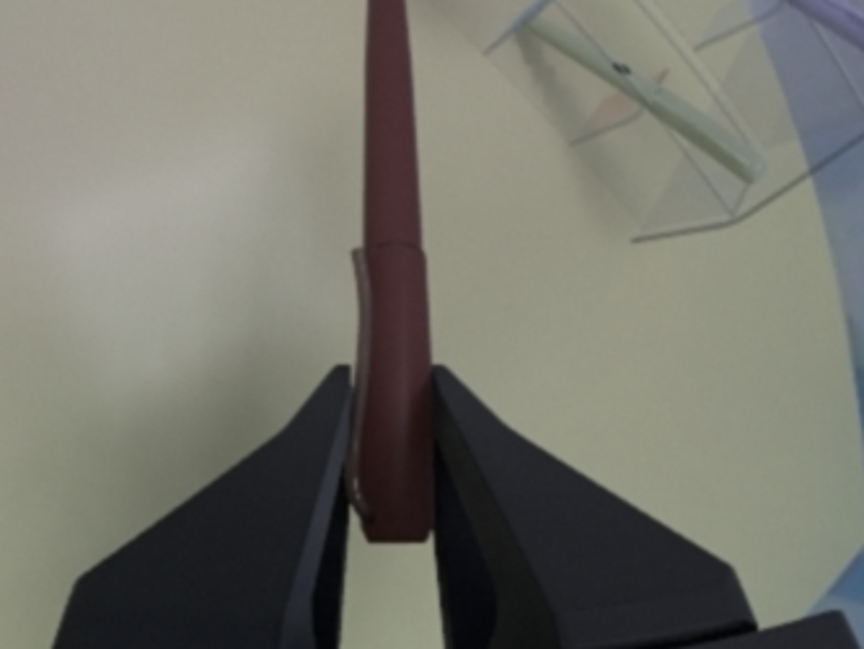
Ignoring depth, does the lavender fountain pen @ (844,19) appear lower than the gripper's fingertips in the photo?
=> no
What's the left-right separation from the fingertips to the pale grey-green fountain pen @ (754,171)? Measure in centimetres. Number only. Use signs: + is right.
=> 14.2
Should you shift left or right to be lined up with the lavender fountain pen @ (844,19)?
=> right
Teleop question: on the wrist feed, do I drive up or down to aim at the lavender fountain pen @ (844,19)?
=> up
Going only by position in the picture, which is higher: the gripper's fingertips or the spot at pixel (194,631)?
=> the gripper's fingertips
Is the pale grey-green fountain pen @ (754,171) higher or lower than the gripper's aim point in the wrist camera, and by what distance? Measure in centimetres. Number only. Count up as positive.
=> 1.4
